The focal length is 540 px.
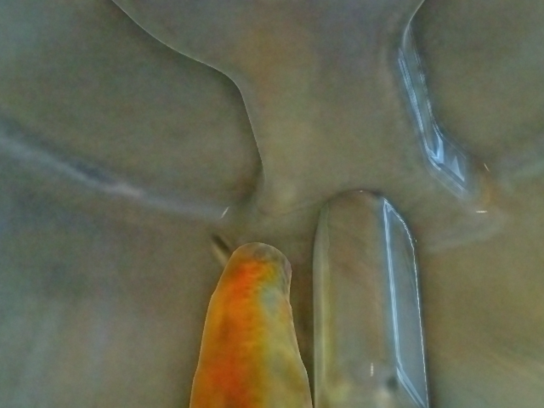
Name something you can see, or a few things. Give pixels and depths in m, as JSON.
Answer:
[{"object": "elongated toy food", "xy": [236, 358], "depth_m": 0.137}]

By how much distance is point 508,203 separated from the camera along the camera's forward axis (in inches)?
6.57

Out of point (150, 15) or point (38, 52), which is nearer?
point (150, 15)

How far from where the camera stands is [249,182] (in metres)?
0.188

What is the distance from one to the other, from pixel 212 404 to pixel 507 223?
10.1cm

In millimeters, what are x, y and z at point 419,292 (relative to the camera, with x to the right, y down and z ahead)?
(46, 28, 169)

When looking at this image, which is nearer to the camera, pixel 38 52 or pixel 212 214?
pixel 38 52

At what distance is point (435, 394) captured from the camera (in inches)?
5.93

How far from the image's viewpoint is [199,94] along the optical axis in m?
0.158

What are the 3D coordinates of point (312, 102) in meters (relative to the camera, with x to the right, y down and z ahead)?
(0.010, -0.026, 0.138)

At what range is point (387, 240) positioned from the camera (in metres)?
0.159

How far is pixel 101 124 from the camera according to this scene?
0.168 m

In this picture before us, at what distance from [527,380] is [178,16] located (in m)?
0.124

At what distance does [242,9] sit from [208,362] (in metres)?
0.087

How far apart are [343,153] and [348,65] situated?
0.031m

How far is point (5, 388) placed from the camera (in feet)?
0.469

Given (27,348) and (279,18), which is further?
(27,348)

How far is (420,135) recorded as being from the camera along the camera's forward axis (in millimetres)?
147
